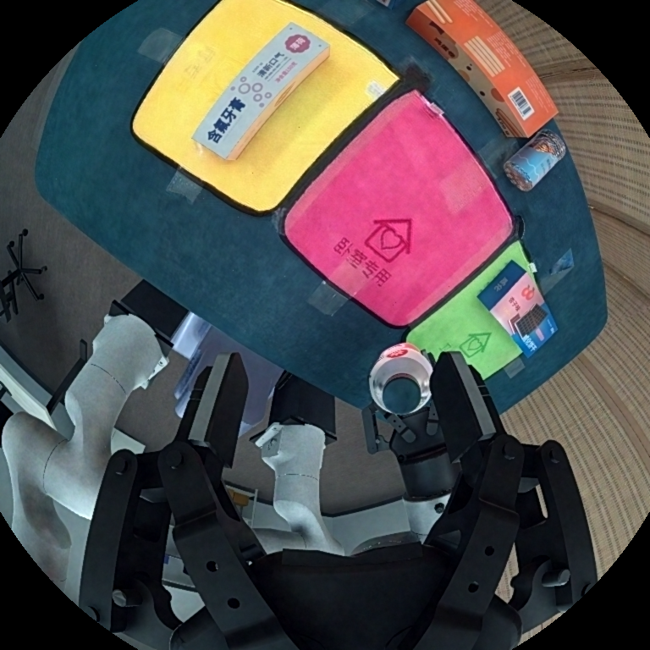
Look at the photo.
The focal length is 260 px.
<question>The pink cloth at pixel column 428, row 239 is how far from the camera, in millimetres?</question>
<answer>~352 millimeters</answer>
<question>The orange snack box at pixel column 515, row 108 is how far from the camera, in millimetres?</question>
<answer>~182 millimeters</answer>
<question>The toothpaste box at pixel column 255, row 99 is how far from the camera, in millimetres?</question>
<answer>~206 millimeters</answer>
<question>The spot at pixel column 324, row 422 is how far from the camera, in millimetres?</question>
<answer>~684 millimeters</answer>
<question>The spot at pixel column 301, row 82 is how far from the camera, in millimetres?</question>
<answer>~220 millimeters</answer>
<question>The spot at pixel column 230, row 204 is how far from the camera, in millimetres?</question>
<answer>~322 millimeters</answer>
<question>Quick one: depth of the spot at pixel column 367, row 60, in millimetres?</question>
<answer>~200 millimeters</answer>
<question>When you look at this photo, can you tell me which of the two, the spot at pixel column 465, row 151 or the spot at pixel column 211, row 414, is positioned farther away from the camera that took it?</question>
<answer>the spot at pixel column 465, row 151</answer>
